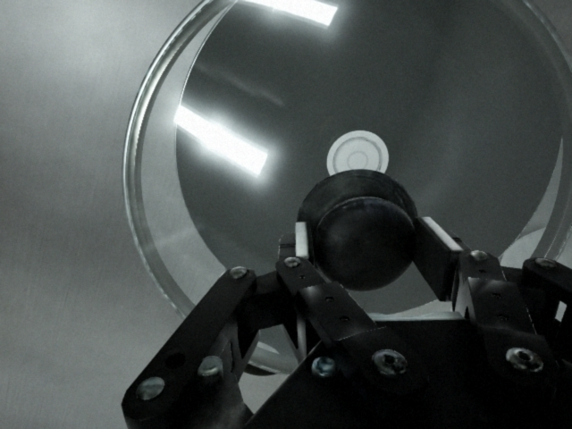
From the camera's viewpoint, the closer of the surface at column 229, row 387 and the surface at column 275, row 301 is the surface at column 229, row 387.
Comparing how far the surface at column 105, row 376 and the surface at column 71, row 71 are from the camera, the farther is the surface at column 105, row 376.
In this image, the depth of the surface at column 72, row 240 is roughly 37.4 cm.
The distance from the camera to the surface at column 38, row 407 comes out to 48.1 cm.
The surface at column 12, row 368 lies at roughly 45.2 cm from the camera.
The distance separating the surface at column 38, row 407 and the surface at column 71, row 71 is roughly 44.8 cm.
